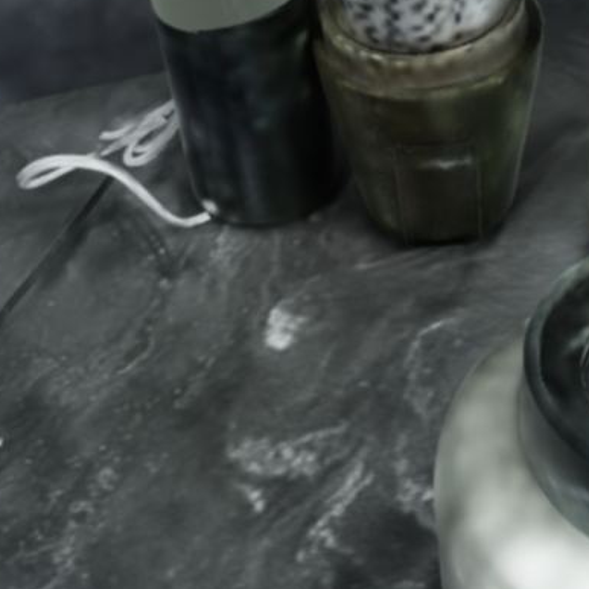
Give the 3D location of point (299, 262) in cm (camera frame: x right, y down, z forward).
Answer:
(0.2, -1.7, 60.6)

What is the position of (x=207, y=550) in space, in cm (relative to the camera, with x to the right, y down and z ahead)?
(-3.8, 11.1, 49.6)

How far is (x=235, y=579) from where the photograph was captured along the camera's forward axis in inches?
19.07

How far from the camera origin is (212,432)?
53.8cm

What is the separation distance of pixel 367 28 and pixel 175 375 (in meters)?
0.196

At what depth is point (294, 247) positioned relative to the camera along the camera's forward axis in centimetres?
61.4

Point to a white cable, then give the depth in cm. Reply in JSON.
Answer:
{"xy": [159, 120], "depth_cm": 67.4}

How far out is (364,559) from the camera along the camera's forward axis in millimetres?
481

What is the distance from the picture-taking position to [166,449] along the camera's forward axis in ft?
1.757

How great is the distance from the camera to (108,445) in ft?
1.780

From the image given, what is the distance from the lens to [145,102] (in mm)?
726

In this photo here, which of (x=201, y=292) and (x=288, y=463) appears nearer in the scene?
(x=288, y=463)

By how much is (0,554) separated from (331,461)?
0.501 feet

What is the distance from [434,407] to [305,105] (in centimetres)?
17.3

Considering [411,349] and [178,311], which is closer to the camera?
[411,349]

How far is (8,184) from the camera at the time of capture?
690mm

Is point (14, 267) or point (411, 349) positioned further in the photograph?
point (14, 267)

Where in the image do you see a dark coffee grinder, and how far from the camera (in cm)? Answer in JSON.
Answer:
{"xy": [267, 142], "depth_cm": 58.7}

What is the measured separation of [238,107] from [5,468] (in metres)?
0.210
